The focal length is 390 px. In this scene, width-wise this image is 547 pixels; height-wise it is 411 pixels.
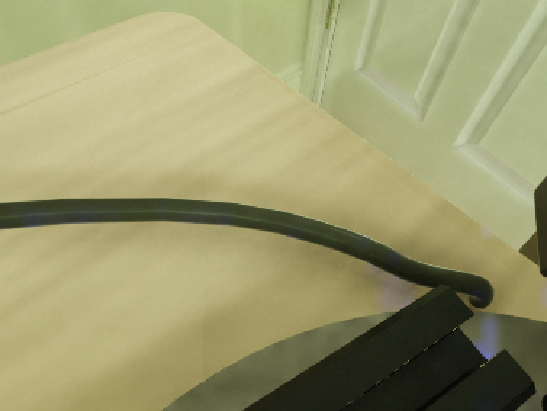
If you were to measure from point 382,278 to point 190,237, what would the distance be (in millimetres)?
49

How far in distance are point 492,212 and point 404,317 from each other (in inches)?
39.72

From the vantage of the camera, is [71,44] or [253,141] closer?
[253,141]

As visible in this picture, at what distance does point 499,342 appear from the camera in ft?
0.276

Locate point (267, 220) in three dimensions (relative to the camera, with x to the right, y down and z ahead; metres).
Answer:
(-0.001, 0.003, 0.076)

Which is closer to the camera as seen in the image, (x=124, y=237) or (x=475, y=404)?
(x=475, y=404)

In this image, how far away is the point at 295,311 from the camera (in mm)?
91

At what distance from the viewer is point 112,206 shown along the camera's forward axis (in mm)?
71

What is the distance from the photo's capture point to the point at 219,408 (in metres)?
0.073

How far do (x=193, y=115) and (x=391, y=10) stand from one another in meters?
0.929

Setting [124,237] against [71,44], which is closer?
[124,237]

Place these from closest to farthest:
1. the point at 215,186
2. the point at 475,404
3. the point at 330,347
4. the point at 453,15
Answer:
the point at 475,404 < the point at 330,347 < the point at 215,186 < the point at 453,15

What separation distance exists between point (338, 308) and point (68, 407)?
0.059m

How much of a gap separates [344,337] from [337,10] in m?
1.114

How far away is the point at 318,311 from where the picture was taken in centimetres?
9.2

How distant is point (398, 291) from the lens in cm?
9.6

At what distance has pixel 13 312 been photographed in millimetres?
87

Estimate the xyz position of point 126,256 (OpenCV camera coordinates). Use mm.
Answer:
(-36, 12, 96)

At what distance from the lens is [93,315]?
8.8 cm

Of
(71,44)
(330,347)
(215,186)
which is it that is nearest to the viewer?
(330,347)

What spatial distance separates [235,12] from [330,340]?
38.96 inches

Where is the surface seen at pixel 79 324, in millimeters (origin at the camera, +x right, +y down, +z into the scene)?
(-43, 26, 86)

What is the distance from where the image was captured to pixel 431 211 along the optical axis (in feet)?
0.362
